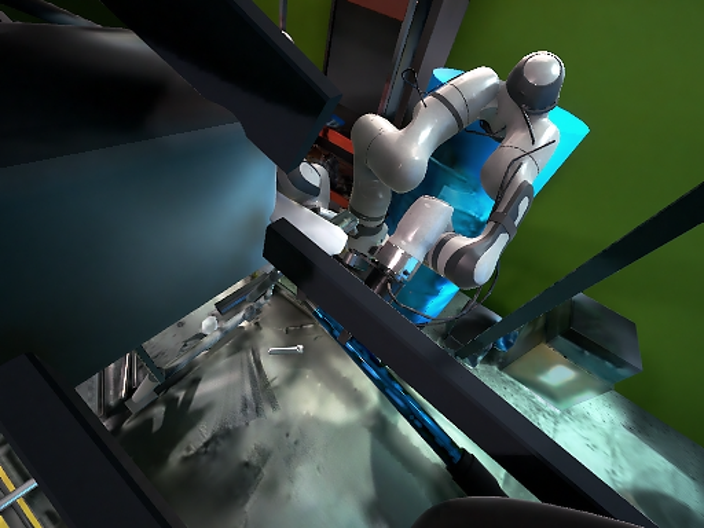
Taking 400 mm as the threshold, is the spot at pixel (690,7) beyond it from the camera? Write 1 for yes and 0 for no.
1
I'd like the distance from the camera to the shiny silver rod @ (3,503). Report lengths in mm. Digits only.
385
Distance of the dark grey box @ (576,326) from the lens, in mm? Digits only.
1299
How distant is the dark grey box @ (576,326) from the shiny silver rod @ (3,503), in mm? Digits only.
1784
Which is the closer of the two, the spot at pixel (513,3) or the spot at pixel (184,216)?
spot at pixel (184,216)
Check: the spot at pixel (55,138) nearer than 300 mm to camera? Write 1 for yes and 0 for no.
1
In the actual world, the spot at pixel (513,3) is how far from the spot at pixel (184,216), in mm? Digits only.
1589
